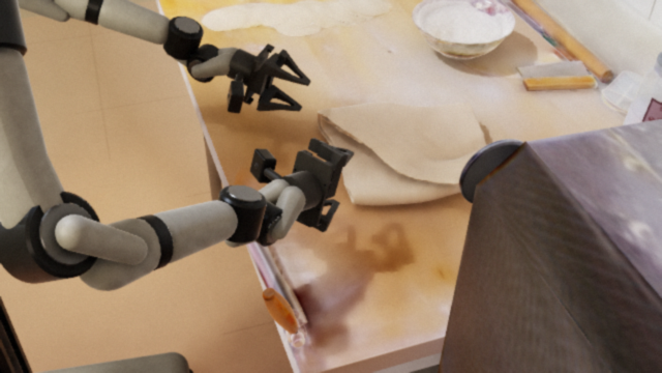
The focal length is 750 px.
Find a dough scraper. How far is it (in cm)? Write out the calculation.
Position in the image: (548, 79)
Endpoints: (522, 77), (588, 74)
Size in the image = sqrt((588 - 522)^2 + (77 - 74)^2) = 66 px
Actual size: about 14.2 cm
Depth = focal length * actual size / size in the image = 750 * 14.2 / 66 = 161.4 cm
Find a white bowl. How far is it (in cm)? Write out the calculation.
Position in the image: (448, 46)
Endpoints: (419, 30), (514, 30)
Size in the image = 514 - 419 = 95 px
Actual size: about 20.2 cm
Depth = focal length * actual size / size in the image = 750 * 20.2 / 95 = 159.5 cm
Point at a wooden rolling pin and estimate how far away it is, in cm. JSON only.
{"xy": [589, 63], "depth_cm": 165.6}
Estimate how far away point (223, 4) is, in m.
1.831
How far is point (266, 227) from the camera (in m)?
1.019
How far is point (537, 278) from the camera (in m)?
0.768
